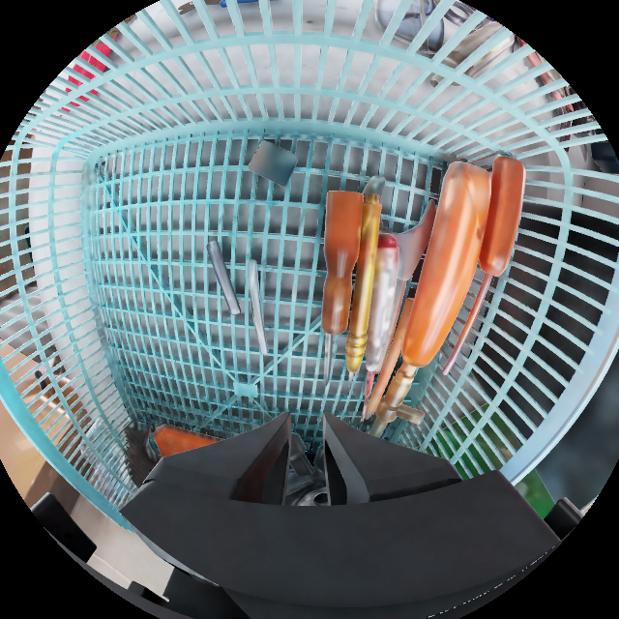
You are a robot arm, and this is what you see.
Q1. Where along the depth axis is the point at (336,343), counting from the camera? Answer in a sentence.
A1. In camera coordinates, the point at (336,343) has a depth of 144 millimeters.

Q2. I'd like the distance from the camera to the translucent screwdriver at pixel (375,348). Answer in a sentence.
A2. In this image, the depth of the translucent screwdriver at pixel (375,348) is roughly 133 millimeters.

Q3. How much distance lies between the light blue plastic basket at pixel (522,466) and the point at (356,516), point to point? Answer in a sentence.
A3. distance from the light blue plastic basket at pixel (522,466) to the point at (356,516) is roughly 116 millimeters

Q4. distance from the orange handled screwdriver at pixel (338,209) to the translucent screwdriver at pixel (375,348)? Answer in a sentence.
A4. distance from the orange handled screwdriver at pixel (338,209) to the translucent screwdriver at pixel (375,348) is roughly 80 millimeters

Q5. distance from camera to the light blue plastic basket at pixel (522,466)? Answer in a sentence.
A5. The distance between the lens and the light blue plastic basket at pixel (522,466) is 64 millimeters.

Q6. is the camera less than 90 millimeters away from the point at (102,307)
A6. No

